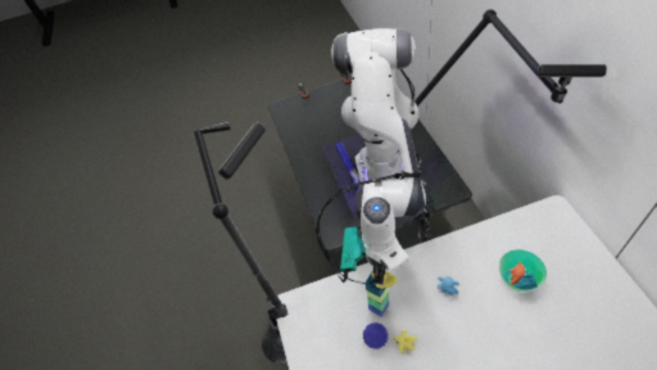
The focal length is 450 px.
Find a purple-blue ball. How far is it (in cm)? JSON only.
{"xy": [371, 338], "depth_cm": 145.8}
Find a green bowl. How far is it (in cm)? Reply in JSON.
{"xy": [540, 273], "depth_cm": 154.2}
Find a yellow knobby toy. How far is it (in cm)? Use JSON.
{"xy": [406, 343], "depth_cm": 146.0}
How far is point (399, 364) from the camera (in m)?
1.47
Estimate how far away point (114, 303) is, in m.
2.59
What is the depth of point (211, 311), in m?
2.48
